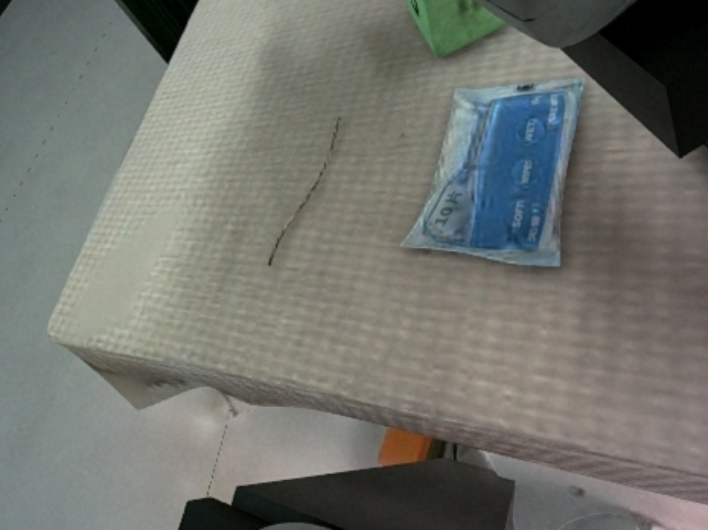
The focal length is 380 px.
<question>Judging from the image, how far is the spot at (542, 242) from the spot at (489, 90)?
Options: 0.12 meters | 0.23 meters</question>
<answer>0.12 meters</answer>
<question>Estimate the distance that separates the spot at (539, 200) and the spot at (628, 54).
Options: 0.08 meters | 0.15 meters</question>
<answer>0.15 meters</answer>
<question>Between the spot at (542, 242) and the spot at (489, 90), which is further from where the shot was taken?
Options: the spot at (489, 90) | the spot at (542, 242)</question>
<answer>the spot at (489, 90)</answer>
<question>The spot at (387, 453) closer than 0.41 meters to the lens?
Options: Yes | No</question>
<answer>No</answer>
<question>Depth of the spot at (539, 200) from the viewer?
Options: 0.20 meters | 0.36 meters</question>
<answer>0.20 meters</answer>
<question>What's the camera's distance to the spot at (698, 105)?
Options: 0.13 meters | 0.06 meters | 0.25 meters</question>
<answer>0.06 meters</answer>
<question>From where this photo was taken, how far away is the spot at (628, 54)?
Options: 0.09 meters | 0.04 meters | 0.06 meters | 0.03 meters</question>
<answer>0.06 meters</answer>
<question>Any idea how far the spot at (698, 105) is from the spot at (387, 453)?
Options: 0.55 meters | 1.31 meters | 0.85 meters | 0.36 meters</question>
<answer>0.85 meters</answer>
